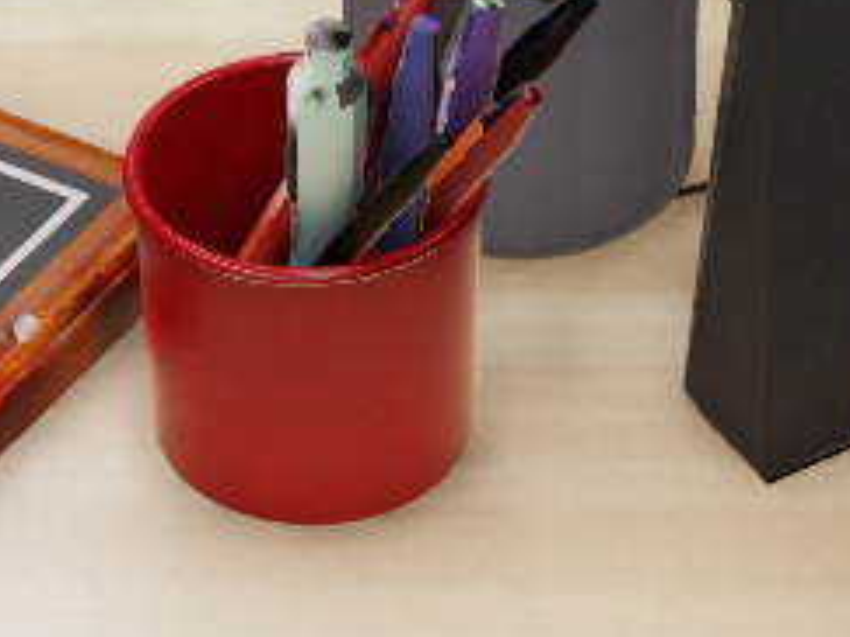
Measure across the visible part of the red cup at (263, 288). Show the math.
Real span ≈ 7.8 cm
Edge pixels: (144, 288), (479, 288)
Span in the image = 479 − 144 = 335 px
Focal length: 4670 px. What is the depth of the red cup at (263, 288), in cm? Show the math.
Distance = focal length × real span / span in the image = 4670 × 7.8 / 335 = 108.7 cm
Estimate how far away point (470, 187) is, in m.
1.053
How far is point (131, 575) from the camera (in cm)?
109.0
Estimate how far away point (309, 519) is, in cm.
109.6
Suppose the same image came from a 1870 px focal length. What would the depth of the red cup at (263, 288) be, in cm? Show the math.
Distance = focal length × real span / span in the image = 1870 × 7.8 / 335 = 43.5 cm
